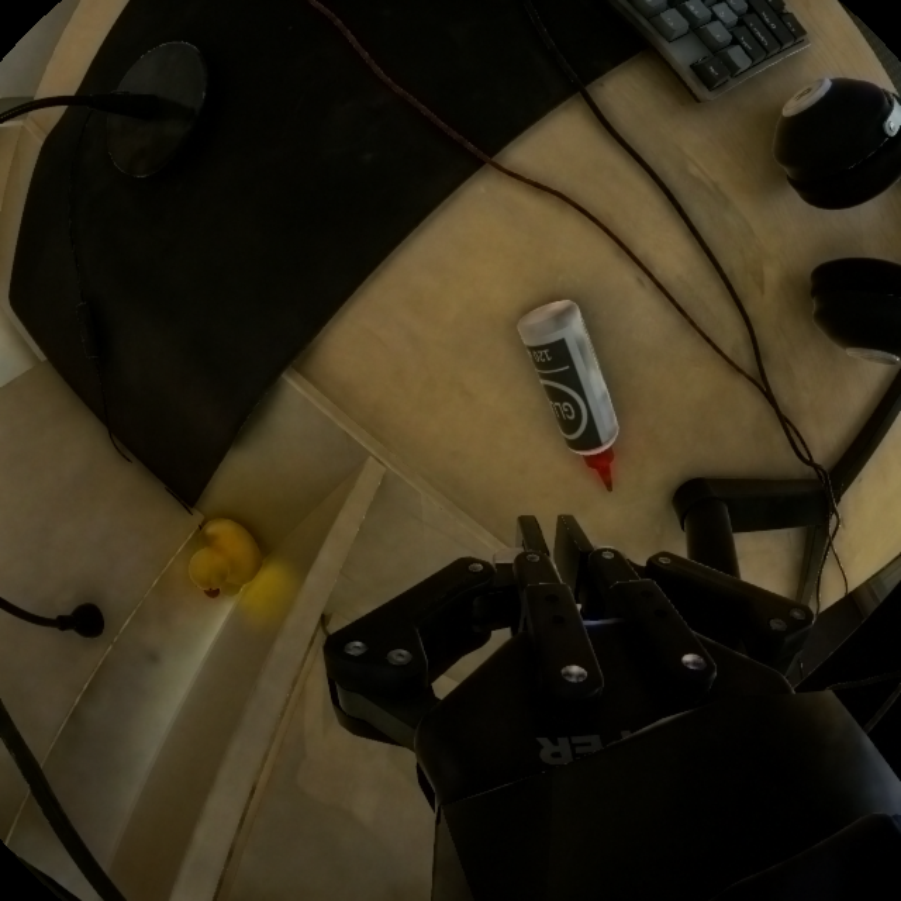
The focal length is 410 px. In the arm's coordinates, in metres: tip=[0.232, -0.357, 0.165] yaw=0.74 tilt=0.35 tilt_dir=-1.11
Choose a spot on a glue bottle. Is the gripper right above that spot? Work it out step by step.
Glue bottle: pixel (575, 356)
Going straight down, the gripper lands at: (532, 389)
Error right in the image ~ 0.021 m
Error up in the image ~ 0.041 m
Image right, in the arm's axes = (cos(yaw), sin(yaw)) = (cos(0.74), sin(0.74)) = (0.738, 0.674)
Image up, in the arm's axes = (-sin(yaw), cos(yaw)) = (-0.674, 0.738)
Move = error right * image right + error up * image up = 0.021 * (0.738, 0.674) + 0.041 * (-0.674, 0.738) = (-0.012, 0.044) m
Goal = tip + move = (0.232, -0.357) + (-0.012, 0.044) = (0.220, -0.313) m
Distance to move = sqrt((-0.012)**2 + 0.044**2) = 0.046 m
Lined up (within 0.02 m)? 0.046 >= 0.02, so no
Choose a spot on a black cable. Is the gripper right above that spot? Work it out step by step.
Black cable: pixel (773, 403)
Going straight down, the gripper lands at: (532, 389)
Error right in the image ~ 0.195 m
Error up in the image ~ 0.018 m, after correcting for the viewing angle (in raw pixels, the point is below the landing spot)
Image right, in the arm's axes = (cos(yaw), sin(yaw)) = (cos(0.74), sin(0.74)) = (0.738, 0.674)
Image up, in the arm's axes = (-sin(yaw), cos(yaw)) = (-0.674, 0.738)
Move = error right * image right + error up * image up = 0.195 * (0.738, 0.674) + 0.018 * (-0.674, 0.738) = (0.132, 0.145) m
Goal = tip + move = (0.232, -0.357) + (0.132, 0.145) = (0.364, -0.212) m
Distance to move = sqrt(0.132**2 + 0.145**2) = 0.196 m
Lined up (within 0.02 m)? 0.196 >= 0.02, so no
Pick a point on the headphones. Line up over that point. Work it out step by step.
Headphones: pixel (817, 178)
Going straight down, the gripper lands at: (532, 389)
Error right in the image ~ 0.155 m
Error up in the image ~ 0.182 m
Image right, in the arm's axes = (cos(yaw), sin(yaw)) = (cos(0.74), sin(0.74)) = (0.738, 0.674)
Image up, in the arm's axes = (-sin(yaw), cos(yaw)) = (-0.674, 0.738)
Move = error right * image right + error up * image up = 0.155 * (0.738, 0.674) + 0.182 * (-0.674, 0.738) = (-0.008, 0.239) m
Goal = tip + move = (0.232, -0.357) + (-0.008, 0.239) = (0.224, -0.118) m
Distance to move = sqrt((-0.008)**2 + 0.239**2) = 0.239 m
Lined up already (within 0.02 m)? 0.239 >= 0.02, so no
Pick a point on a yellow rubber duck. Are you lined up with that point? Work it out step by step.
Yellow rubber duck: pixel (217, 544)
Going straight down, the gripper lands at: (532, 389)
Error right in the image ~ -0.297 m
Error up in the image ~ -0.162 m
Image right, in the arm's axes = (cos(yaw), sin(yaw)) = (cos(0.74), sin(0.74)) = (0.738, 0.674)
Image up, in the arm's axes = (-sin(yaw), cos(yaw)) = (-0.674, 0.738)
Move = error right * image right + error up * image up = -0.297 * (0.738, 0.674) + (-0.162) * (-0.674, 0.738) = (-0.110, -0.320) m
Goal = tip + move = (0.232, -0.357) + (-0.110, -0.320) = (0.122, -0.677) m
Distance to move = sqrt((-0.110)**2 + (-0.320)**2) = 0.338 m
Lined up (within 0.02 m)? 0.338 >= 0.02, so no
